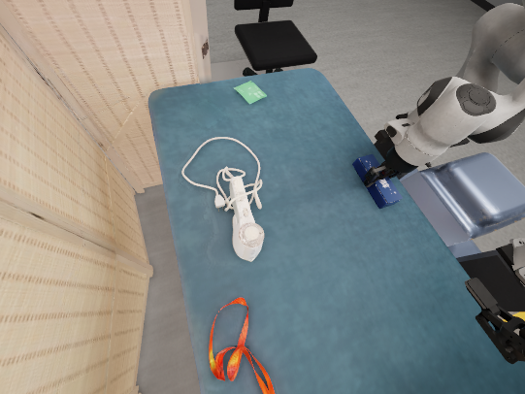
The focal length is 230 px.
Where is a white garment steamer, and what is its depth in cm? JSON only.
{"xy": [248, 234], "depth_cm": 50.6}
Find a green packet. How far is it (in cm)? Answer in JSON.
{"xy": [248, 93], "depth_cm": 87.5}
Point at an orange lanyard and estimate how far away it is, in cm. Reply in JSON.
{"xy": [231, 371], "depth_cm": 43.6}
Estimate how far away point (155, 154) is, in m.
1.162
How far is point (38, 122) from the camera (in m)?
0.626
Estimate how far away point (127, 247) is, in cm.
93.6
